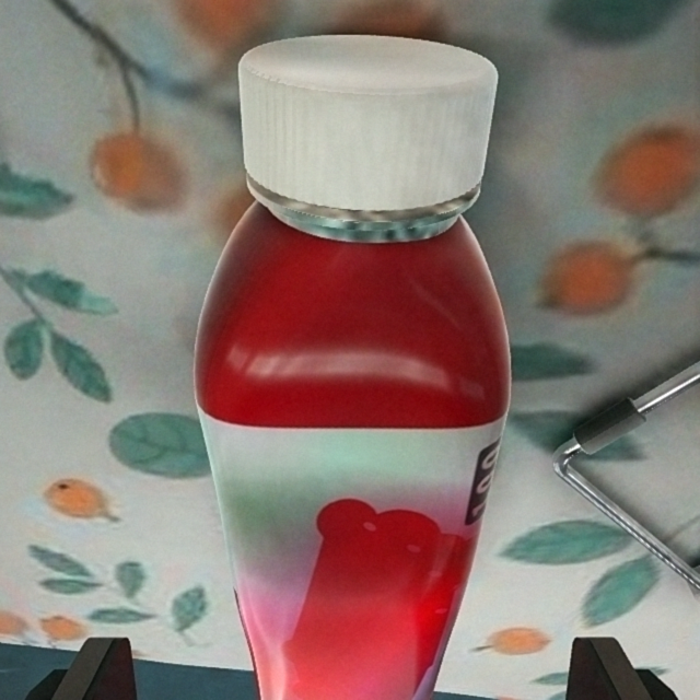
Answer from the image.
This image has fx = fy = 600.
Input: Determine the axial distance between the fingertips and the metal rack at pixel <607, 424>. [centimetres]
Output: 6.0 centimeters
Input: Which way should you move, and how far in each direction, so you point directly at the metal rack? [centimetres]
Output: right by 7.4 centimeters and up by 2.5 centimeters
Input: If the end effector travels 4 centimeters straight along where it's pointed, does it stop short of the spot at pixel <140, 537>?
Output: yes
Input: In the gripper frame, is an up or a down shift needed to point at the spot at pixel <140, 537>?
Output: down
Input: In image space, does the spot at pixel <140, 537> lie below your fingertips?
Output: no
